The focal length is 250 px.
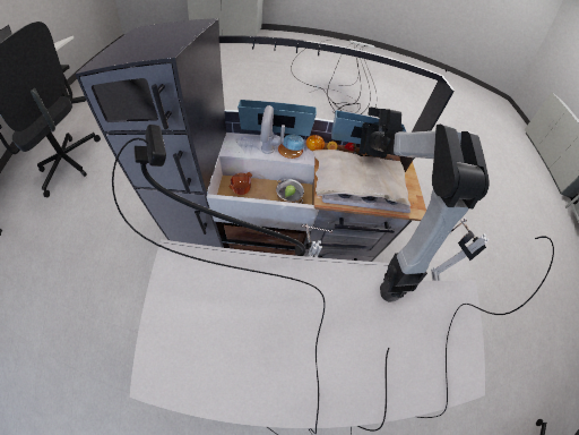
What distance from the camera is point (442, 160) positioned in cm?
35.2

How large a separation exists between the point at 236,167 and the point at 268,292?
1.551ft

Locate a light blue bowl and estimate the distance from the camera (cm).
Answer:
(297, 144), 82.6 cm

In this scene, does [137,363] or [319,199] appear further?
[319,199]

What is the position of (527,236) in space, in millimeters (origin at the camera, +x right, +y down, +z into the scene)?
(2036, 160, 1466)

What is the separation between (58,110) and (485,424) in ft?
10.494

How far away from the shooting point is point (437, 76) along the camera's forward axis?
59.6 centimetres

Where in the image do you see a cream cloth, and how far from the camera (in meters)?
(366, 179), 0.768 meters

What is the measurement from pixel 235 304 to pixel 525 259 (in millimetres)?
2132

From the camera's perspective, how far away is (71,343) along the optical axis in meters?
0.828

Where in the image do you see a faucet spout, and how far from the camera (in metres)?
(268, 126), 0.641 metres

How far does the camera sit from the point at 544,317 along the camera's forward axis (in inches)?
43.12

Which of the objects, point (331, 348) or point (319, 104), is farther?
point (319, 104)

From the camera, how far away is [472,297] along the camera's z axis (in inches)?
23.91

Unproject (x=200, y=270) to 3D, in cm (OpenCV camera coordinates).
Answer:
(-22.0, 13.1, 59.0)

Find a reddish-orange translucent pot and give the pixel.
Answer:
(241, 185)

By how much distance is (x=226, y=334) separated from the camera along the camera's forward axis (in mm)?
518

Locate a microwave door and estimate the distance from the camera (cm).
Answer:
(135, 105), 46.5 cm

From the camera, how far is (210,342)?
0.503 m

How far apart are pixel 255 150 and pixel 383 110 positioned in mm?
446

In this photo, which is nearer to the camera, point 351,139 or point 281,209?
point 281,209

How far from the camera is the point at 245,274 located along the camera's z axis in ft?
1.959
